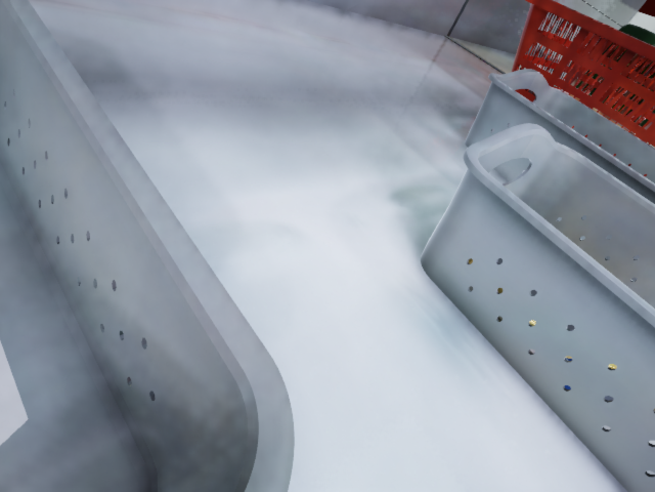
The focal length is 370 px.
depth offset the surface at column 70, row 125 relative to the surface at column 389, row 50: -41.4 cm
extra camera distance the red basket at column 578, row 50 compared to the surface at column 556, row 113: 20.7 cm
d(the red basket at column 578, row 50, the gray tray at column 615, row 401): 70.4 cm
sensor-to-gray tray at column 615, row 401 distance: 13.5 cm
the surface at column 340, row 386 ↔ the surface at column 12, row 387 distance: 9.2 cm
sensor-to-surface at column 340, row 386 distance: 12.6 cm
